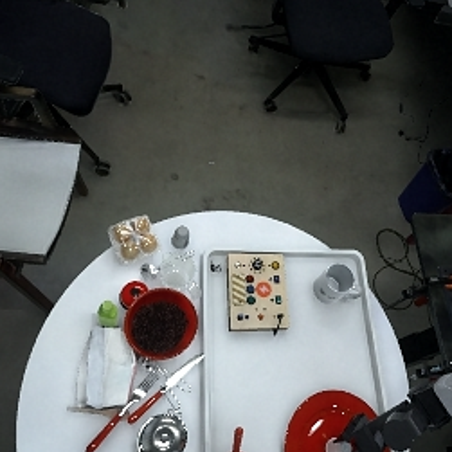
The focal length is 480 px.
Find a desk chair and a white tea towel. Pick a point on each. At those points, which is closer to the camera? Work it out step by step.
Desk chair: pixel (339, 0), depth ~ 232.6 cm
White tea towel: pixel (114, 352), depth ~ 106.2 cm
Depths: 106.2 < 232.6
Answer: white tea towel
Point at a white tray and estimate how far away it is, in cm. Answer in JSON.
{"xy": [285, 373], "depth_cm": 116.0}
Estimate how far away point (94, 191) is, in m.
2.039
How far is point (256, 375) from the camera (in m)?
1.140
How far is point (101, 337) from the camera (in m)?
1.072
